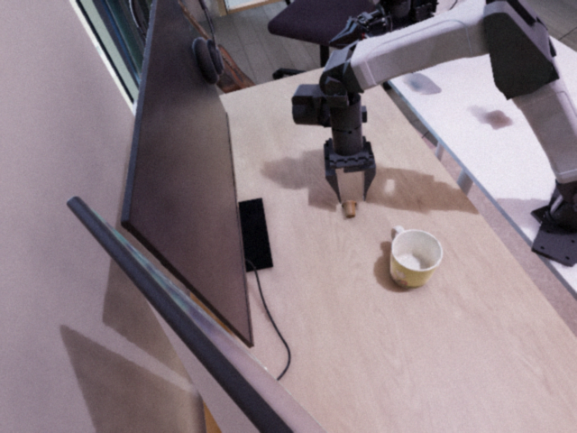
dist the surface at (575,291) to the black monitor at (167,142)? 27.2 inches
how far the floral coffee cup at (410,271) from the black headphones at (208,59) 19.8 inches
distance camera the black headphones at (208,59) 25.3 inches
